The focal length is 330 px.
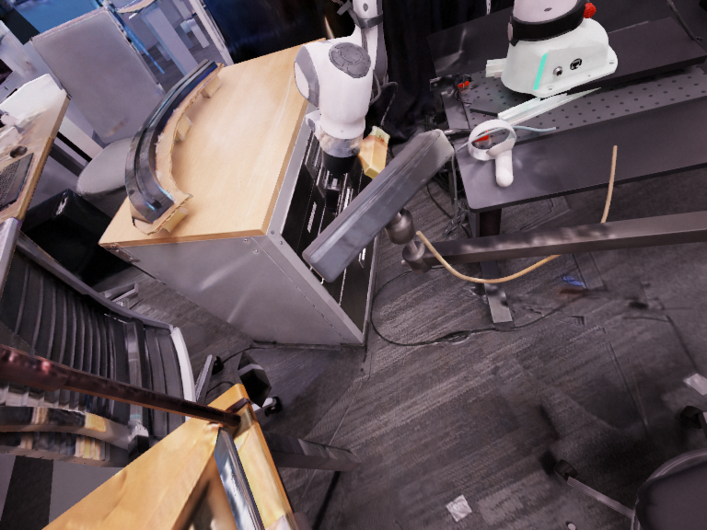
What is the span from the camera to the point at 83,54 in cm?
165.9

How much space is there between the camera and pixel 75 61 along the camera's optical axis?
1.693 meters

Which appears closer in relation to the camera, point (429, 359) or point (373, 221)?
point (373, 221)

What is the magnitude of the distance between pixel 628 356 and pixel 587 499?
1.504ft

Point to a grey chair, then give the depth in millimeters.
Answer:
(102,82), 1762 millimeters

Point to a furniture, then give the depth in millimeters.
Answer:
(296, 200), 780 millimeters

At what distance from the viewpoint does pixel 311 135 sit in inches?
34.30

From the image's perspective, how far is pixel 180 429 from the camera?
25.60 inches

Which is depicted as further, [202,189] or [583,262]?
[583,262]

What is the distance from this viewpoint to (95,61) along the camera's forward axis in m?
1.675

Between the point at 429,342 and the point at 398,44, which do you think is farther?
the point at 398,44

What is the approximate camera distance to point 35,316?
0.660m

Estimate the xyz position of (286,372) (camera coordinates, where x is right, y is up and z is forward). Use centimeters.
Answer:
(-28.9, -46.4, 144.2)

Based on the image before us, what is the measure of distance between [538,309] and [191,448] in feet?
3.923

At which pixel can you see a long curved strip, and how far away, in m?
(144, 155), 0.788 m

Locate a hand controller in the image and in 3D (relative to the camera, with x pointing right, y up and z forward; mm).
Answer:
[506, 170], at (308, 189, 668)

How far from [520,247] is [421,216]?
1347mm

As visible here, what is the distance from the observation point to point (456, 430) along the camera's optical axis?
1.136 metres

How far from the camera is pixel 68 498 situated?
36.19 inches

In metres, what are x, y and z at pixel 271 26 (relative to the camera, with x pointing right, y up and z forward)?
(-0.352, 1.020, 1.422)

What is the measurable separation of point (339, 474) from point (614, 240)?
3.918 feet
